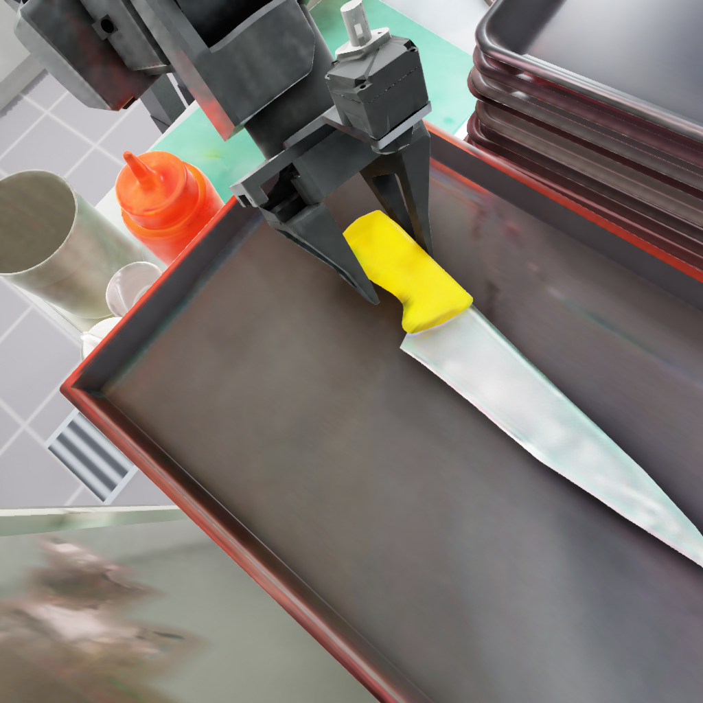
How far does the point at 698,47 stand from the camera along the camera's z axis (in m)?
0.238

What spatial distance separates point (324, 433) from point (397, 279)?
10.5cm

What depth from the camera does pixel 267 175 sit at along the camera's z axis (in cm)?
20.9

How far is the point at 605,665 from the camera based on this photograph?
0.231 m

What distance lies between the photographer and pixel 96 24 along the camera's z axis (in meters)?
0.296

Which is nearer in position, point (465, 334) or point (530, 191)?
point (465, 334)

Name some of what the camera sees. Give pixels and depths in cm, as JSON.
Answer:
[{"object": "knife", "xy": [523, 393], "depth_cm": 25.4}]

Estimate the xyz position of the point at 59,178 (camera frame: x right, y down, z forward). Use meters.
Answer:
(-0.302, -0.179, 0.463)

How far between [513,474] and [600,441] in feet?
0.163

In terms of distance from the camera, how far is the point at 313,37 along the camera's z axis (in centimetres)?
19.8

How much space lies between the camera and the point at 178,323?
31.1cm

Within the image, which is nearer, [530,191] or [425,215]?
[425,215]

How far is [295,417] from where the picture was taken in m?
0.284

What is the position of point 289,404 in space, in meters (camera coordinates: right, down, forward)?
(-0.040, 0.034, 0.287)

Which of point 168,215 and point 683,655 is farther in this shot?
point 168,215

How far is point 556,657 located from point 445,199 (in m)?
0.282

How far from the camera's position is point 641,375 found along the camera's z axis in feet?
0.879

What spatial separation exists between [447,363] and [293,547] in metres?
0.141
